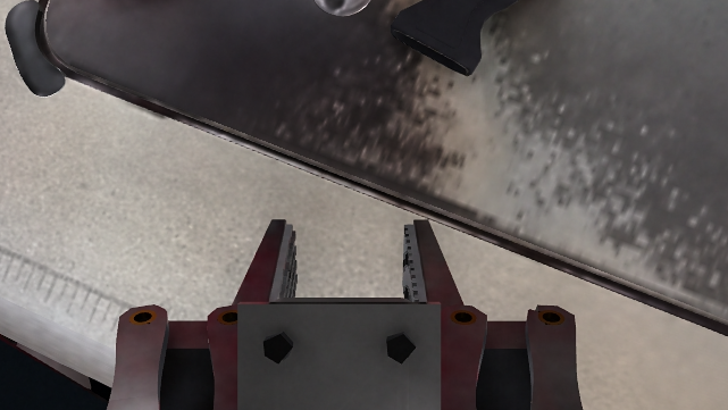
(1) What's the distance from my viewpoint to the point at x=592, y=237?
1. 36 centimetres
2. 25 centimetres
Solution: 2
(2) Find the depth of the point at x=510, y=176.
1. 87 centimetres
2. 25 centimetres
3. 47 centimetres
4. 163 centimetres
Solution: 2
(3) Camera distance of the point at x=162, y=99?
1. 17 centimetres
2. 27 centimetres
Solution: 2
